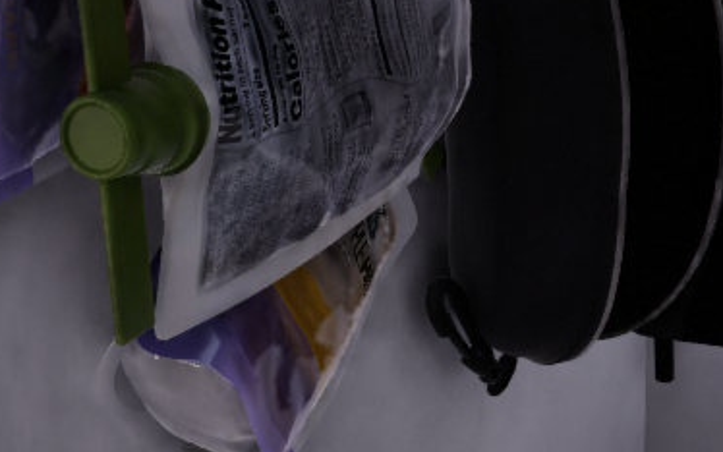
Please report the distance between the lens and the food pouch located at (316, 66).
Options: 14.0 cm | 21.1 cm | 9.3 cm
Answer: 21.1 cm
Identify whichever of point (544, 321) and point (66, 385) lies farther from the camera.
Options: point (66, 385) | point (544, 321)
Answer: point (544, 321)
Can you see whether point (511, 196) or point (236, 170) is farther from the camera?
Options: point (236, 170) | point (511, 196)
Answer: point (511, 196)
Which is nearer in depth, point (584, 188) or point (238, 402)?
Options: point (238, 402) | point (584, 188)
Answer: point (238, 402)
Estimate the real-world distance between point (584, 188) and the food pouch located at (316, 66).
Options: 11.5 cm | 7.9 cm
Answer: 11.5 cm
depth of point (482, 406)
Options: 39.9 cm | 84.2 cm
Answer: 39.9 cm
